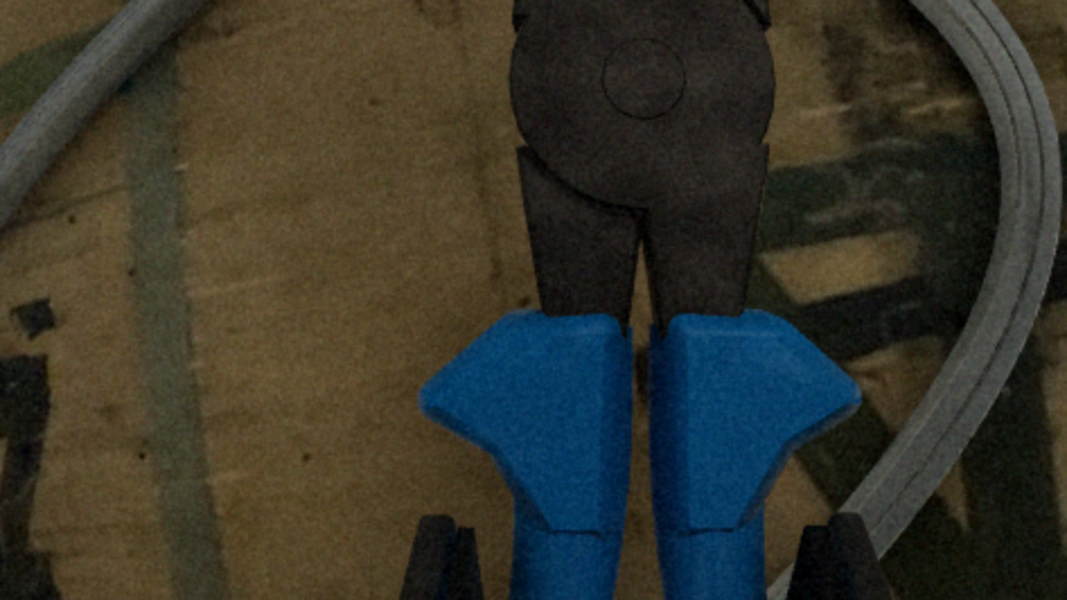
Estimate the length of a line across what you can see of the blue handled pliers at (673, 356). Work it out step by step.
Actual size ≈ 4.3 cm
Edge pixels: (453, 356), (827, 356)
Size in pixels = 827 - 453 = 374 px
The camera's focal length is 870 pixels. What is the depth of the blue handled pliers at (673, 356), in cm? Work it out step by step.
Depth = focal length × actual size / size in pixels = 870 × 4.3 / 374 = 10.0 cm
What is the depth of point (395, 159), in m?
0.189
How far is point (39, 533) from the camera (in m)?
0.193
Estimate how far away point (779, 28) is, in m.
0.183
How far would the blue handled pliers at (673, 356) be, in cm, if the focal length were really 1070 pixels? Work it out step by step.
Depth = focal length × actual size / size in pixels = 1070 × 4.3 / 374 = 12.3 cm
